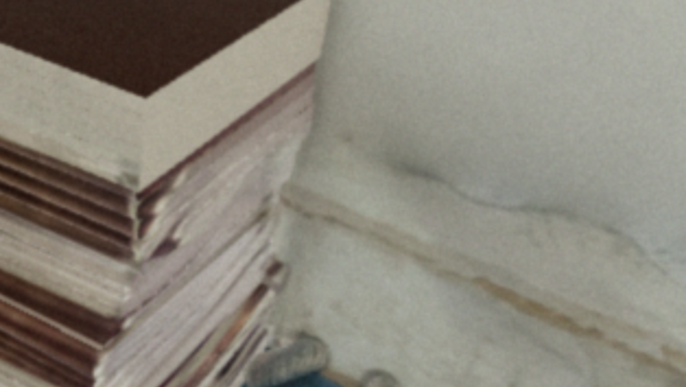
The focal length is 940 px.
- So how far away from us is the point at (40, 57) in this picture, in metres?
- 0.451 metres
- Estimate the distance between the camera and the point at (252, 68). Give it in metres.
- 0.527 metres
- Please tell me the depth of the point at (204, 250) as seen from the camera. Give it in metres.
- 0.601 metres
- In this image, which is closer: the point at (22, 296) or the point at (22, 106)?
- the point at (22, 106)
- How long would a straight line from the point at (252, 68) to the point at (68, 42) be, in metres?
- 0.104 metres
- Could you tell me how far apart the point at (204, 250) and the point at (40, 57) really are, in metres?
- 0.189 metres
